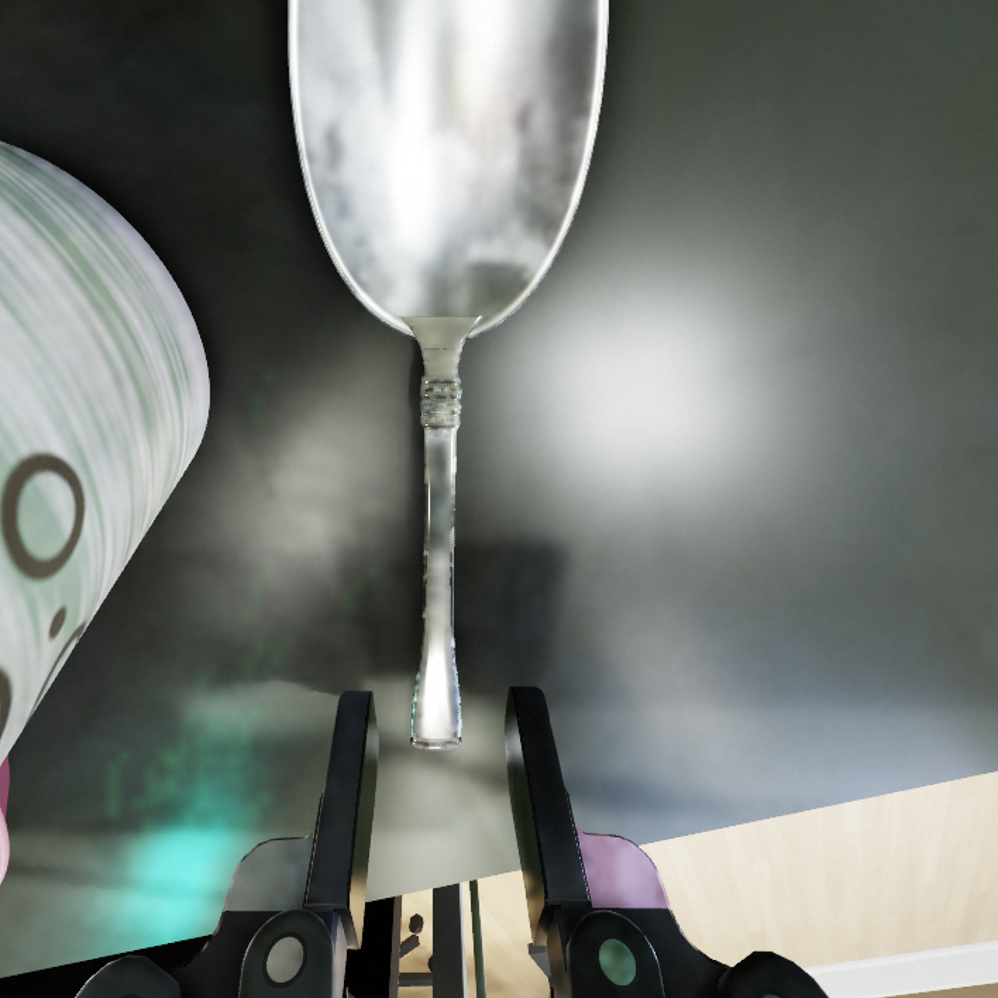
> sideways offset the surface at <587, 509> vs gripper
I need it in centimeters. Positive means right.
3
> The silver spoon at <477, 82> within 26 cm of the fingers' ends?
yes
> Work out how far the gripper fingertips are from the surface at <993, 716>. I need it in centimeters.
14
> Give the lateral move that would center the gripper on the surface at <730, 485>. I need it in centimeters. Count right as positive.
5
> What is the distance between the camera and the surface at <587, 509>? I need it in centimeters.
10
